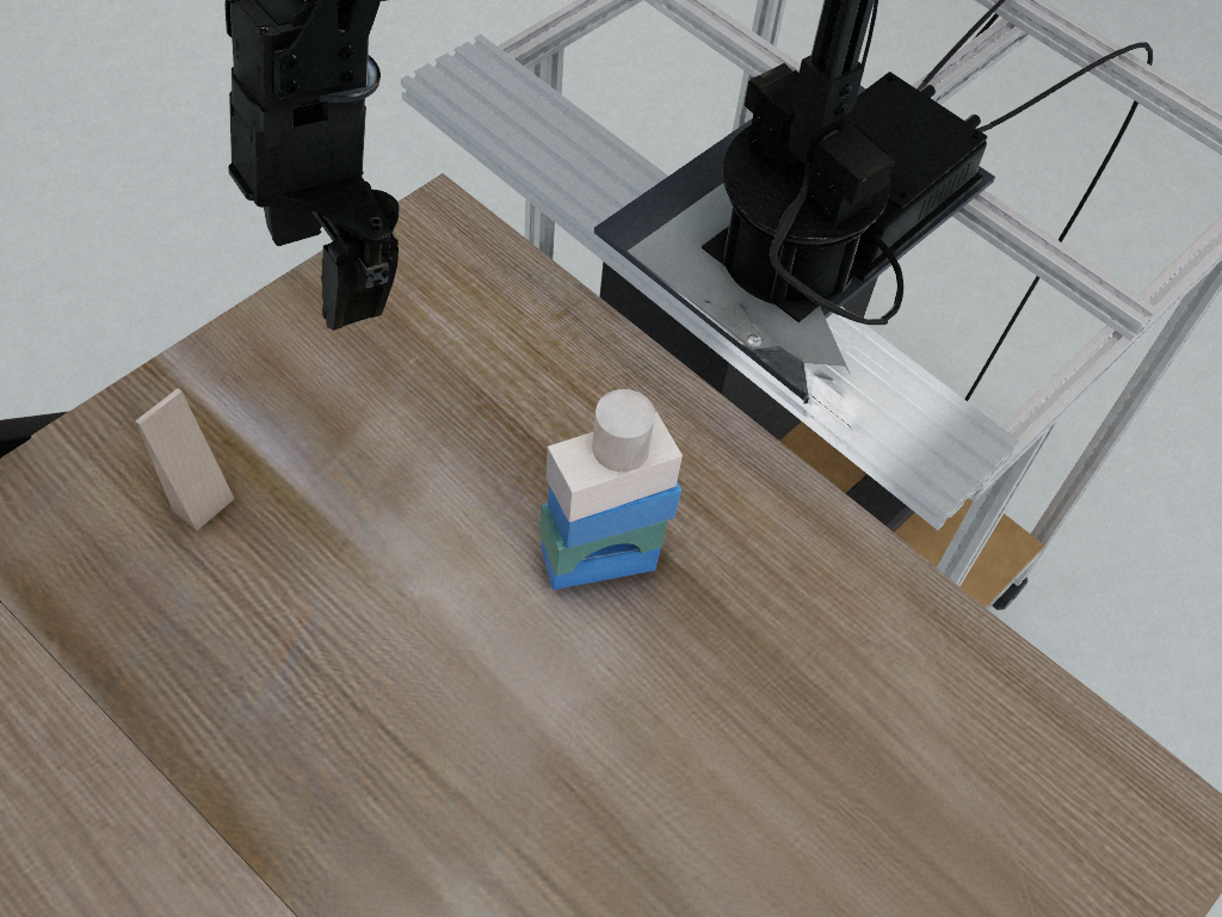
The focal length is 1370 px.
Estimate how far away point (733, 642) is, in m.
0.755
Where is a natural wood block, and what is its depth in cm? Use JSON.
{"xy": [587, 497], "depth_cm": 67.0}
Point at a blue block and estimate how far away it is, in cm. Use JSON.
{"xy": [616, 517], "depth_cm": 69.9}
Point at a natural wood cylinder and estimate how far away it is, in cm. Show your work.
Position in the image: (625, 424)
Edges: (618, 471), (628, 389)
Apparent size = √((628 - 618)² + (471 - 389)²) = 83 px
Real size ≈ 4.1 cm
Distance from the camera = focal length × real size / apparent size = 1370 × 4.1 / 83 = 67.7 cm
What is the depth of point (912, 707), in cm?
74.1
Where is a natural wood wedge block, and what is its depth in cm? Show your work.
Position in the image: (176, 441)
Edges: (157, 473), (209, 448)
Apparent size = √((209 - 157)² + (473 - 448)²) = 58 px
Real size ≈ 3.1 cm
Distance from the camera = focal length × real size / apparent size = 1370 × 3.1 / 58 = 73.2 cm
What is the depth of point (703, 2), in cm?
106.2
